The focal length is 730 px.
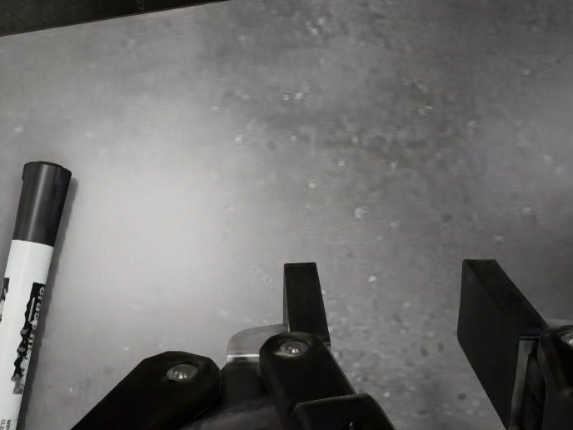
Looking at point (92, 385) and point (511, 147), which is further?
point (511, 147)

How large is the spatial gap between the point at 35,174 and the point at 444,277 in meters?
0.17

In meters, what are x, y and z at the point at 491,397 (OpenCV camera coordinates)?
(0.042, 0.037, 0.150)

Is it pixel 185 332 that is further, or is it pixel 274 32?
pixel 274 32

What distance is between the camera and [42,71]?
0.32 m

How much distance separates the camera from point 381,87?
32.7cm

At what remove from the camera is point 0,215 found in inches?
11.93

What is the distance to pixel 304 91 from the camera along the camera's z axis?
1.062ft

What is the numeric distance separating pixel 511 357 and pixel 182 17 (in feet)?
0.78

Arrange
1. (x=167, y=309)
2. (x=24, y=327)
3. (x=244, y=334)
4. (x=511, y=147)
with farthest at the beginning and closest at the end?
(x=511, y=147), (x=167, y=309), (x=24, y=327), (x=244, y=334)

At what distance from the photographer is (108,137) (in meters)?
0.31

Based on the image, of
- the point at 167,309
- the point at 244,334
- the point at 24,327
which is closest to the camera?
the point at 244,334

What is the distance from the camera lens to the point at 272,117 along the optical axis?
320mm

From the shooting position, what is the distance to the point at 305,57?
1.072 feet

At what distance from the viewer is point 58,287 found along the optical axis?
29.9 centimetres

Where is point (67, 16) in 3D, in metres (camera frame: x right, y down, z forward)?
(-0.404, -0.366, 1.346)

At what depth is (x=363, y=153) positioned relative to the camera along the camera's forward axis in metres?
0.32

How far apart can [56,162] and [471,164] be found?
0.591 feet

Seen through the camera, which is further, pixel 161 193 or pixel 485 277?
pixel 161 193

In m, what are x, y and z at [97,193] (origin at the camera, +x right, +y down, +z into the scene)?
(-0.079, -0.009, 0.308)

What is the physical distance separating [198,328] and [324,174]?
0.278ft

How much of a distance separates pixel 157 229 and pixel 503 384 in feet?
0.63

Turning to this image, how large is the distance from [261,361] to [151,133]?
0.21 meters
